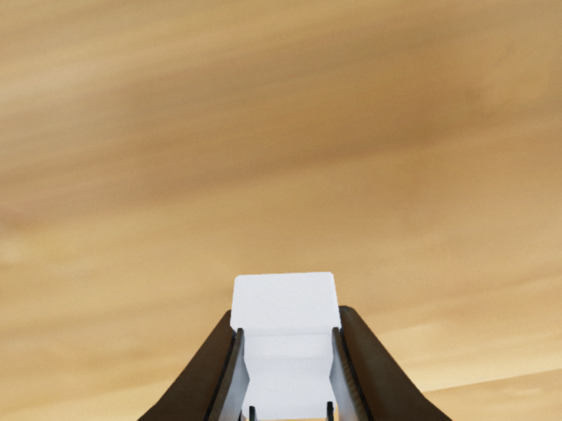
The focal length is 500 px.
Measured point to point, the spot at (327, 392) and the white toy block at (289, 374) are 0.008 m apart.
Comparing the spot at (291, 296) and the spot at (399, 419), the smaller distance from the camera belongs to the spot at (399, 419).
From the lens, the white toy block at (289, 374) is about 0.087 m away.
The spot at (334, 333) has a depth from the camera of 0.086 m.
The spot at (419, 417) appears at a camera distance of 0.060 m.
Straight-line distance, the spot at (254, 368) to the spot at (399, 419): 0.032 m.
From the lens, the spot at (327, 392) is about 0.090 m away.
